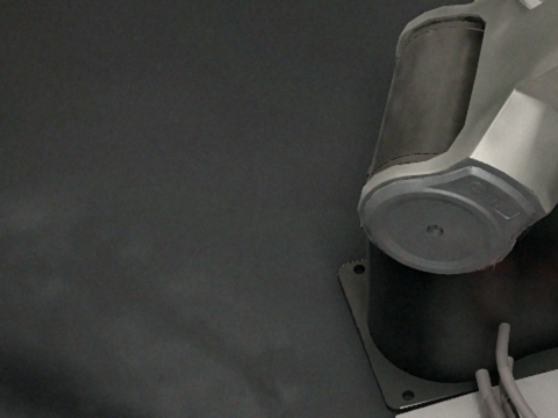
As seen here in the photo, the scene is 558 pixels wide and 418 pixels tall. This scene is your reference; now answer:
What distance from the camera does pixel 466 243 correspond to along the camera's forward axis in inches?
42.34

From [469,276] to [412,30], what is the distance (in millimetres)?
102

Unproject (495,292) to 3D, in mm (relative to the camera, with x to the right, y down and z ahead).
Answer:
(88, 34, 1129)

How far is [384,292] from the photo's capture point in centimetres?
114.6

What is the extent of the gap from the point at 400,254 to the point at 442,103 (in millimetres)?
62

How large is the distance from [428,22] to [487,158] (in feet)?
0.320

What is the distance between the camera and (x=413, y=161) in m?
1.060

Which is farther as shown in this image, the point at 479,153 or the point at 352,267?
the point at 352,267

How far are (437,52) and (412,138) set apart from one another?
44 mm

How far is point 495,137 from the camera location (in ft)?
3.408

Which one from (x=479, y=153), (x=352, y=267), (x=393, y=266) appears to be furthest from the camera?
(x=352, y=267)

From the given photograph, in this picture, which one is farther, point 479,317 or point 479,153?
point 479,317

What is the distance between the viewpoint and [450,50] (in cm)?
109.2

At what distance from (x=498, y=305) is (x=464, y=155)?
0.116 metres

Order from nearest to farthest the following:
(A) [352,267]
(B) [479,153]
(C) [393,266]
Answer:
(B) [479,153]
(C) [393,266]
(A) [352,267]

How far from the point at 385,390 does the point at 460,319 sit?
0.055m

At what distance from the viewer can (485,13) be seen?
3.579 feet

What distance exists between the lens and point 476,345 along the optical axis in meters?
1.153

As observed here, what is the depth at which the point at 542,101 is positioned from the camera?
1041 millimetres

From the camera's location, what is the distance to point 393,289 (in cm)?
113.8

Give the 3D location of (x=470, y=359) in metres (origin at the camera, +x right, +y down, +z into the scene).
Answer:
(0.080, 0.063, 1.161)

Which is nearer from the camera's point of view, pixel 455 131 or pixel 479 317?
pixel 455 131

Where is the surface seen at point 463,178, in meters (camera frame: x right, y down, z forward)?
(0.070, -0.012, 1.045)
